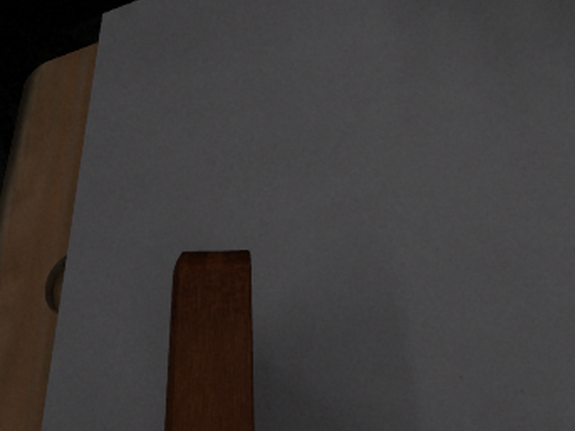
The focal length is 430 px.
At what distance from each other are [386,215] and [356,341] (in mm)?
71

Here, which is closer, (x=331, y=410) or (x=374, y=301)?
(x=331, y=410)

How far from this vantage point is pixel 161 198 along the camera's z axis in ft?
0.929

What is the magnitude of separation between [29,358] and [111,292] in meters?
0.086

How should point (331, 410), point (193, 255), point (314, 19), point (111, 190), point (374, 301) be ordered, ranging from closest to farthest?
point (193, 255) < point (331, 410) < point (374, 301) < point (111, 190) < point (314, 19)

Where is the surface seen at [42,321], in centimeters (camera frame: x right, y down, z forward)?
(-17.7, 7.6, 27.9)

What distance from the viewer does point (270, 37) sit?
33.1 centimetres

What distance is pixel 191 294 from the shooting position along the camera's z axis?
0.108m

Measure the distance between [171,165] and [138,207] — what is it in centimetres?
3.7

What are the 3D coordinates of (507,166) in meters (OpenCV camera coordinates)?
(0.108, -0.021, 0.241)

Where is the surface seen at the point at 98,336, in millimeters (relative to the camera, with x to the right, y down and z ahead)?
(-118, 75, 242)

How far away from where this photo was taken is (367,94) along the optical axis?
0.285 m

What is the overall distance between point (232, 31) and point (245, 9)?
0.071 feet

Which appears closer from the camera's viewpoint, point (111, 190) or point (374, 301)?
point (374, 301)

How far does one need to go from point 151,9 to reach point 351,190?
0.258 meters

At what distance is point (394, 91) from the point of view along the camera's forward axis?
0.923ft

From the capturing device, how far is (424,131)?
26.3cm

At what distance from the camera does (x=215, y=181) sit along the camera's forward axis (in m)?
0.279

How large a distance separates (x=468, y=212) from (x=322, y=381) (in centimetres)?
11.2

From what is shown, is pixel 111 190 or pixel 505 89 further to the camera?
pixel 111 190

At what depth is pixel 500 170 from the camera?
0.241 meters

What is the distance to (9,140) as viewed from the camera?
1111 mm

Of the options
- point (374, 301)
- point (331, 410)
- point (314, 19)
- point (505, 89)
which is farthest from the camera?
point (314, 19)
